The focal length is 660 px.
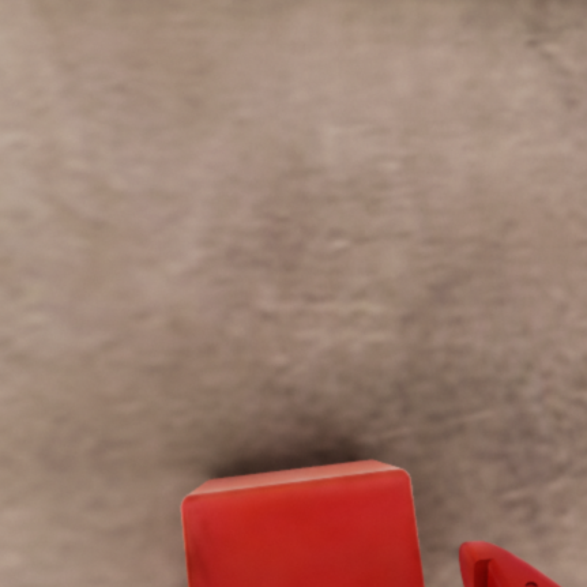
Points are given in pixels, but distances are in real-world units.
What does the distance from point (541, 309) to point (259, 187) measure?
0.07m

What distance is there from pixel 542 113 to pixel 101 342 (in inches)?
4.38

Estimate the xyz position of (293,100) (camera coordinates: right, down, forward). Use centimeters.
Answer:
(0.0, -4.3, 15.2)

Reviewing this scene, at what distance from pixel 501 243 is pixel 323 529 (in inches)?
3.16

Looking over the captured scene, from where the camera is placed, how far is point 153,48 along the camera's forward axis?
0.503ft

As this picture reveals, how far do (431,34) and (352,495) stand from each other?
11.0 cm

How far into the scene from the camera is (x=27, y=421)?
0.14 metres

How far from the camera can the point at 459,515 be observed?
5.28 inches

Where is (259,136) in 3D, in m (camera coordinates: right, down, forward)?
(-0.007, -0.034, 0.150)

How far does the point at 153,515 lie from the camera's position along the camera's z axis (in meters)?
0.13

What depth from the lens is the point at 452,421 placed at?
0.453 ft

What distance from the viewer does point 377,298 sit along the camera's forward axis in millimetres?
143

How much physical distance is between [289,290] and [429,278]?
0.03 m

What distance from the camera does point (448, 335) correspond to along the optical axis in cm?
14.2

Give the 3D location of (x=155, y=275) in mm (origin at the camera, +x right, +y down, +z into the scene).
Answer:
(-29, -3, 143)

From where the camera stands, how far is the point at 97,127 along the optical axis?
0.15 meters

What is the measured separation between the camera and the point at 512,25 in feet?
0.52

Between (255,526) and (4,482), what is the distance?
6.5 centimetres
